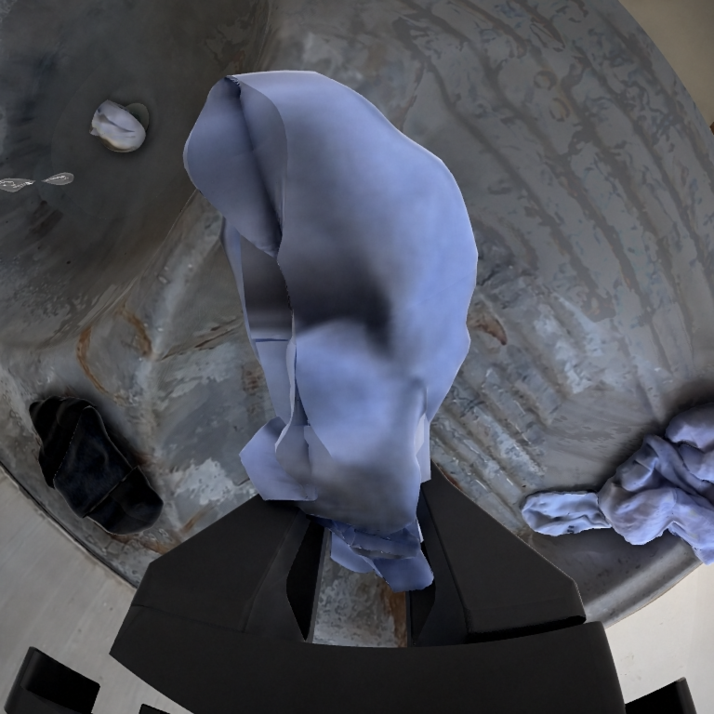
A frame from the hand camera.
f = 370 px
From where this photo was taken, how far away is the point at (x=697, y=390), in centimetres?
Around 22.1 cm.
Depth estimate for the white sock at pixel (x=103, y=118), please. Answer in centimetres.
It's roughly 31.4 cm from the lens.
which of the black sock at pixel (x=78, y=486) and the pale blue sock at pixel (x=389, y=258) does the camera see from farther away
The black sock, by depth.
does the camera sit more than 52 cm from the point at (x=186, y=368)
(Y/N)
N
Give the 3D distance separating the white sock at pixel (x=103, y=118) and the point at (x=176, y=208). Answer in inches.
Just about 7.5 in.
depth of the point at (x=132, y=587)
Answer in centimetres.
I'd estimate 27.0 cm.
